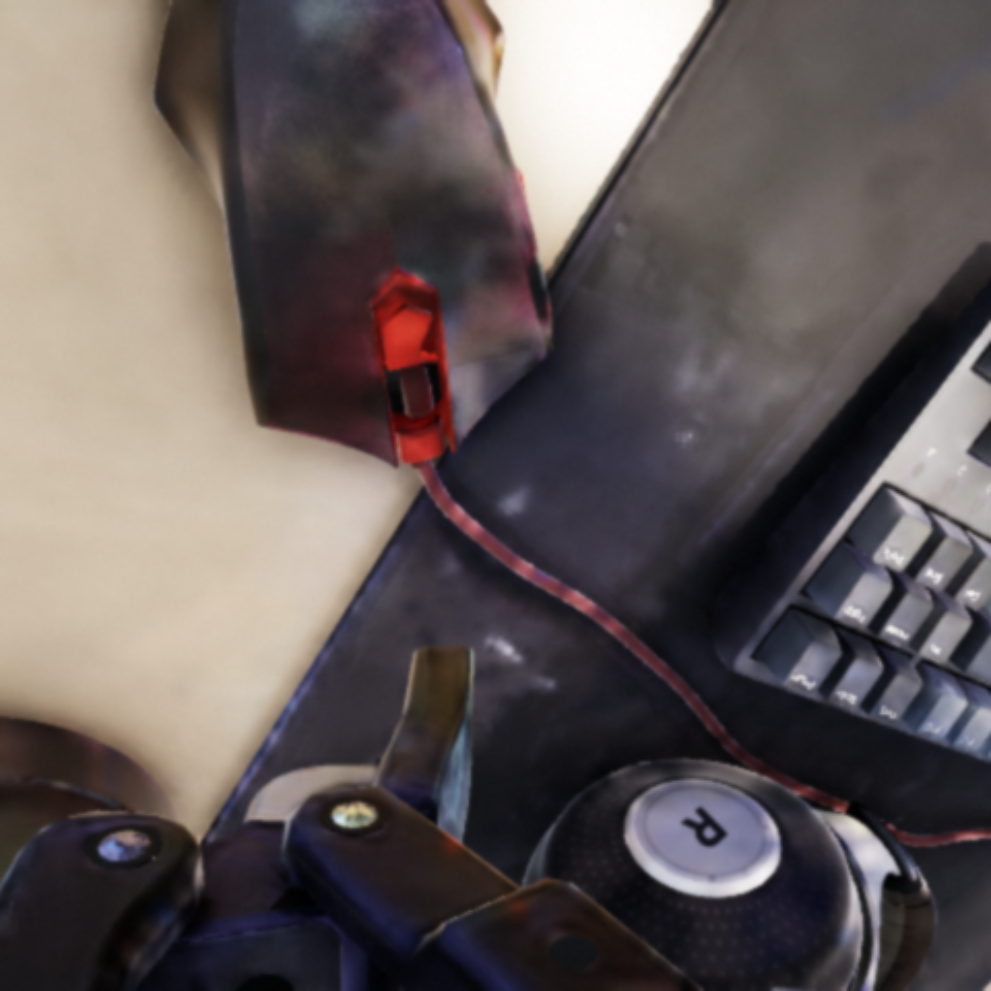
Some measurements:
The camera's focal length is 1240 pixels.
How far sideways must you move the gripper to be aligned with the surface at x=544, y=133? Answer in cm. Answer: 3.8 cm left
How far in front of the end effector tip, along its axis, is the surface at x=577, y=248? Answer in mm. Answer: roughly 138 mm
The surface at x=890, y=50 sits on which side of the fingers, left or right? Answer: right
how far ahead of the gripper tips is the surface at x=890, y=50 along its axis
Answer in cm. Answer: roughly 14.9 cm
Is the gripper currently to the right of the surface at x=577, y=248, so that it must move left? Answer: yep
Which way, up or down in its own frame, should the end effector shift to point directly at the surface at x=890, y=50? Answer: up
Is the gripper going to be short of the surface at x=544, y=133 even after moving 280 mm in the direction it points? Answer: nope
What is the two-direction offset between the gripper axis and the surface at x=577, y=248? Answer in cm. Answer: 3.1 cm left, 4.7 cm up
